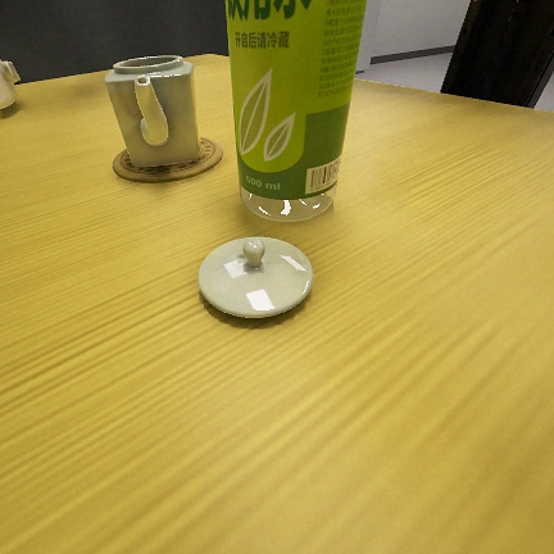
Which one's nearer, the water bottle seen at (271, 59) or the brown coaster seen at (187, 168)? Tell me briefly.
The water bottle is nearer.
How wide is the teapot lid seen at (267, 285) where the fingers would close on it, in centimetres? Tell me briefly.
Just about 3.6 cm.
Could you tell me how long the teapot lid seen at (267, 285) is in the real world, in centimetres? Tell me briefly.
My estimate is 5.4 cm.
